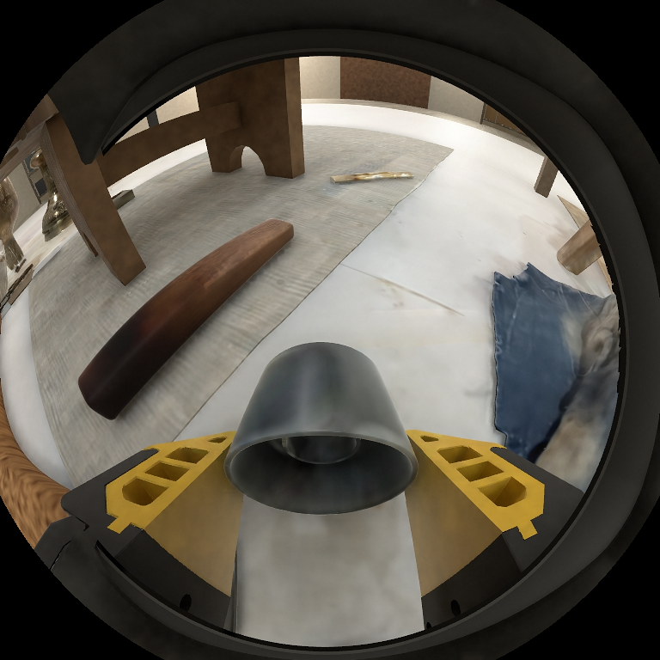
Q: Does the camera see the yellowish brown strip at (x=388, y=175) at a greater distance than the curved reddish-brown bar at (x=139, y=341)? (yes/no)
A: yes
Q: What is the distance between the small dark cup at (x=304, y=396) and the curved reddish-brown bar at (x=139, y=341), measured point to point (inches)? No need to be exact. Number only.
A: 6
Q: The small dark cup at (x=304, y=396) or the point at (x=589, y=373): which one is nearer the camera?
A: small dark cup at (x=304, y=396)
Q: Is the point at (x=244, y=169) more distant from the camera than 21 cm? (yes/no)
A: yes
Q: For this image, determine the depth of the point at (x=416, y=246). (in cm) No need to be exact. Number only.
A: 25
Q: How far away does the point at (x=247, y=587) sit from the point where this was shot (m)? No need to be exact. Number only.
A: 0.08
